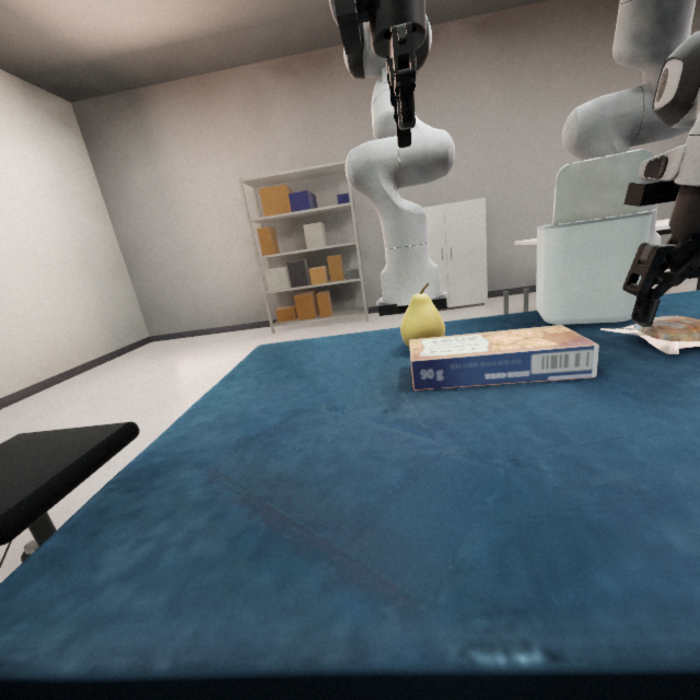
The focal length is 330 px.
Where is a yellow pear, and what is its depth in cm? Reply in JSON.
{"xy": [418, 326], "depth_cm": 50.5}
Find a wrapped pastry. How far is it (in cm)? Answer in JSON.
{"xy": [677, 338], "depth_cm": 40.0}
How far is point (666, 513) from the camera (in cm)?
19.6
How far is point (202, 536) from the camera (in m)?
0.23
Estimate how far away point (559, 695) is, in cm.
14.0
